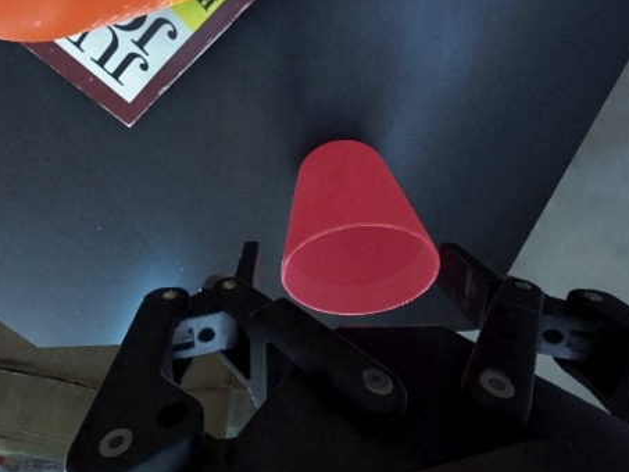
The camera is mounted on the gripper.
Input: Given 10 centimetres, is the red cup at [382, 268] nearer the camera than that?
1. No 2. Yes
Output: 1. No
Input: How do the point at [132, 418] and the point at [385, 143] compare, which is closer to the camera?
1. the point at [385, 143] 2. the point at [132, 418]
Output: 2. the point at [132, 418]
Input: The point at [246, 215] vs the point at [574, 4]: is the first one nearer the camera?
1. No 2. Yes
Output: 1. No
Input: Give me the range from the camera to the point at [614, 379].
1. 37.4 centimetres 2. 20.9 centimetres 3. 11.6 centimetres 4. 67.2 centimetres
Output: 3. 11.6 centimetres
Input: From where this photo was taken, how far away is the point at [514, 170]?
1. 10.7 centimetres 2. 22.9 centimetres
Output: 2. 22.9 centimetres
